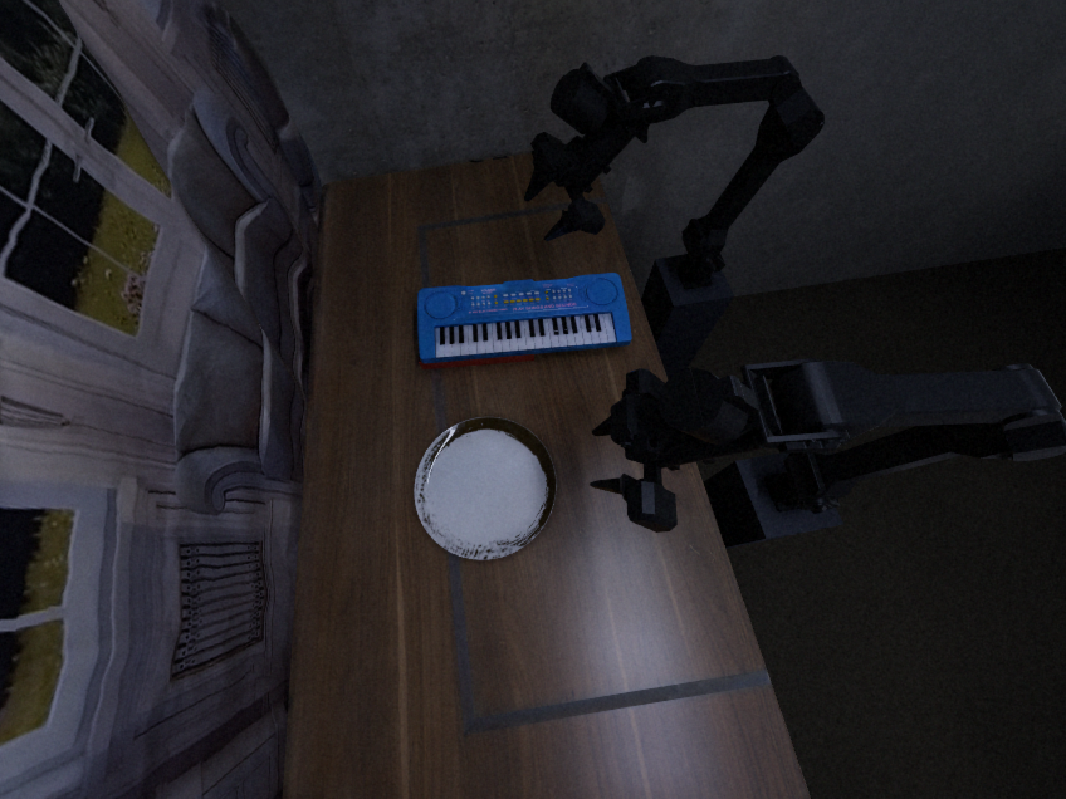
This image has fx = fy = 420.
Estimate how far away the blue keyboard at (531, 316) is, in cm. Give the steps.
Actual size ≈ 42.6 cm
Edges: (417, 326), (627, 308)
Size in the image = √((627 - 417)² + (326 - 308)²) = 211 px
Depth = focal length × actual size / size in the image = 420 × 42.6 / 211 = 84.8 cm
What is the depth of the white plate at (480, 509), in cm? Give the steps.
Actual size ≈ 26.2 cm
Edges: (433, 540), (536, 437)
Size in the image = √((536 - 433)² + (540 - 437)²) = 146 px
Depth = focal length × actual size / size in the image = 420 × 26.2 / 146 = 75.4 cm
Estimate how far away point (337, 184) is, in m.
1.165
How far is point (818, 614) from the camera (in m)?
1.424
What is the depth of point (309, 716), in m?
0.650
